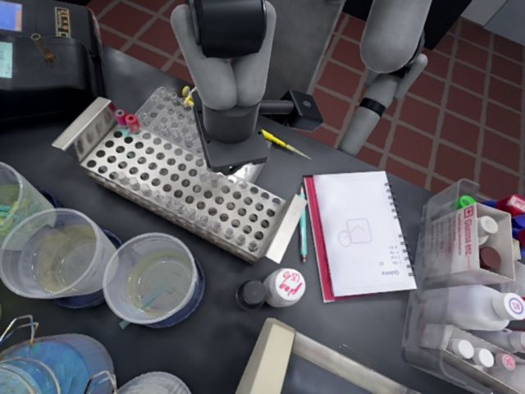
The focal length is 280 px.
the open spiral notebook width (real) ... 14.8 cm
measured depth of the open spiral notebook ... 47.3 cm
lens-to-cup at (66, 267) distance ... 34.5 cm
